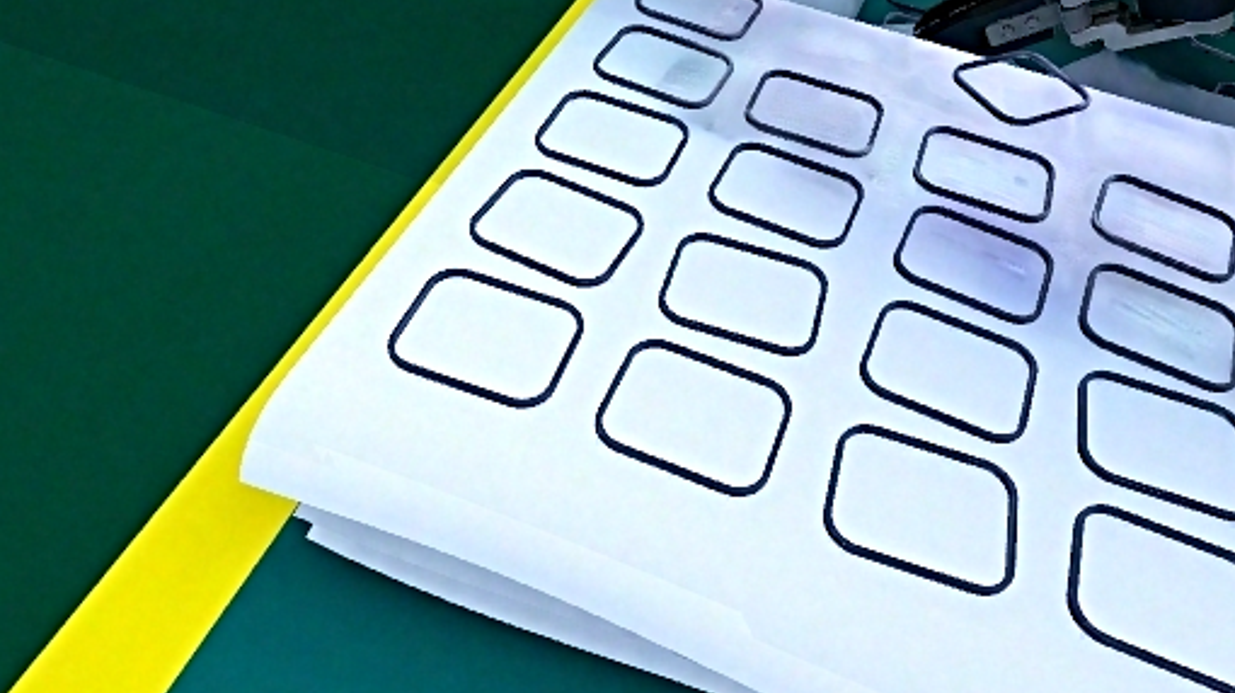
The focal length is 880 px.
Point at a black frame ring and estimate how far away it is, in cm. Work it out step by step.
Position in the image: (1013, 514)
Endpoints: (828, 479), (1016, 538)
Span in the image = √((1016 - 828)² + (538 - 479)²) = 197 px
Real span ≈ 4.4 cm
Depth = focal length × real span / span in the image = 880 × 4.4 / 197 = 19.7 cm
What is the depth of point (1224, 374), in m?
0.242
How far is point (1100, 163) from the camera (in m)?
0.297
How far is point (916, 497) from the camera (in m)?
0.207
